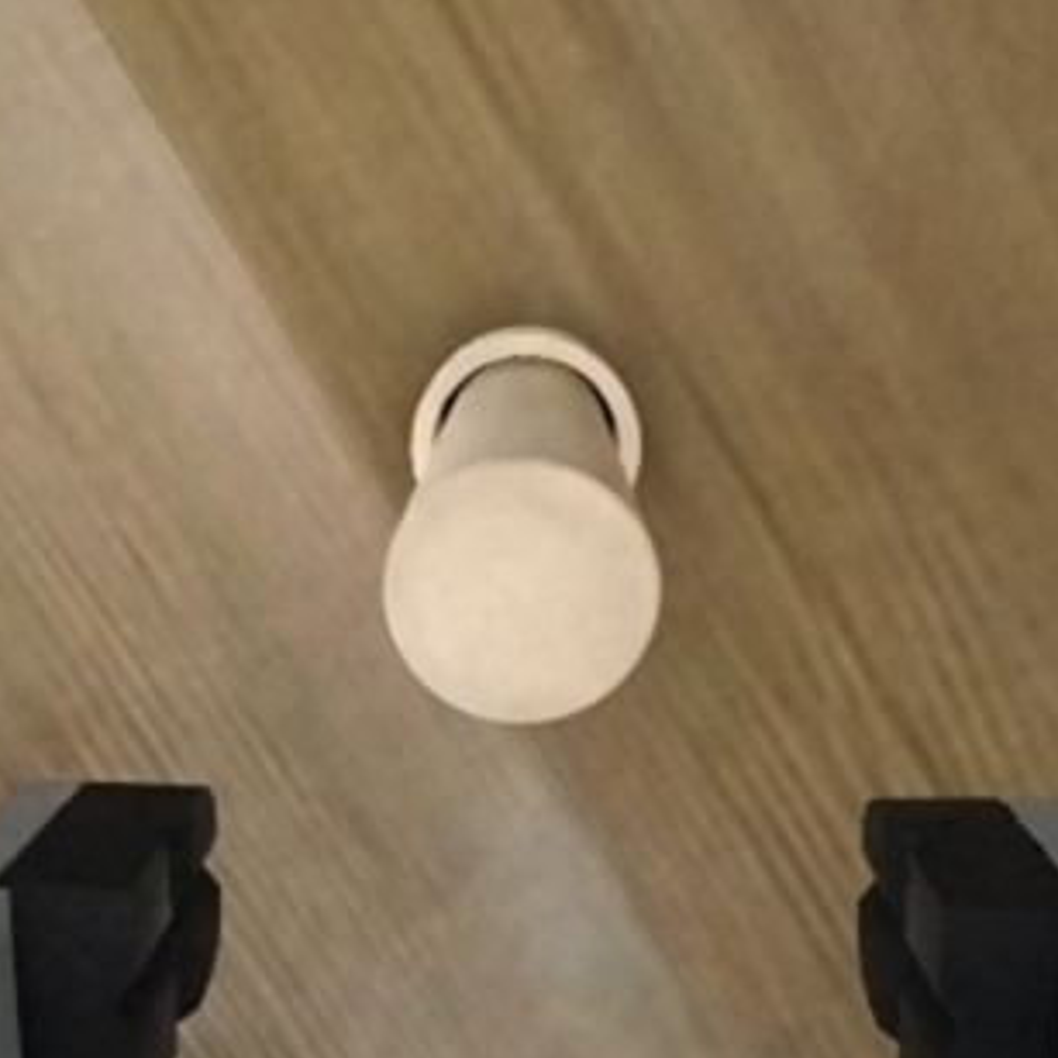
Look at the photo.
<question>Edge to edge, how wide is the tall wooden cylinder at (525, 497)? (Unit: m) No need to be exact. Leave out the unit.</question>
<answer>0.03</answer>
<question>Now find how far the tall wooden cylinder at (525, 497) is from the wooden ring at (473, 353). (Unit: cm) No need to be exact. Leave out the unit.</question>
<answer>8</answer>
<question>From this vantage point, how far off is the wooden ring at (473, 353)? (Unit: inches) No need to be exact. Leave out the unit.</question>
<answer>7</answer>
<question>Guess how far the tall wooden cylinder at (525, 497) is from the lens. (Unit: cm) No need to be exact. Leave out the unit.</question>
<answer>11</answer>
